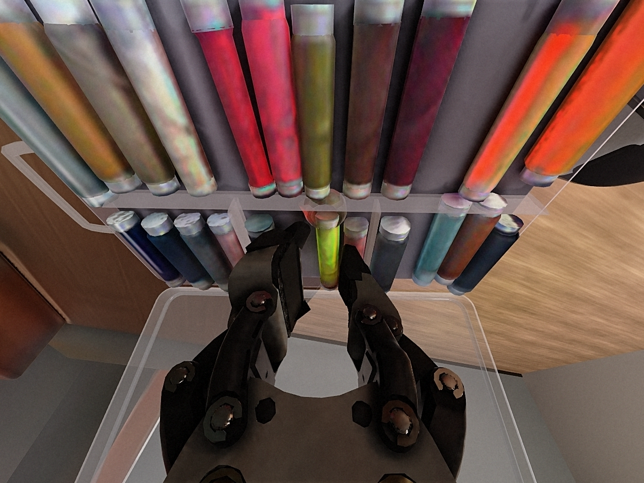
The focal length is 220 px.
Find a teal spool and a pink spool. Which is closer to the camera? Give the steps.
Teal spool: at (438, 236), depth: about 11.7 cm
Pink spool: at (269, 70), depth: about 6.6 cm
Depths: 6.6 < 11.7
Answer: pink spool
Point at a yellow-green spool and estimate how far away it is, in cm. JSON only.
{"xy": [324, 245], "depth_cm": 12.3}
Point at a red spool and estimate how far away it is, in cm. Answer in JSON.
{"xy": [207, 20], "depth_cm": 5.9}
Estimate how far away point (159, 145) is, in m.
0.091
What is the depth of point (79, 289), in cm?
25.2
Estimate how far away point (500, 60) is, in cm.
7.2
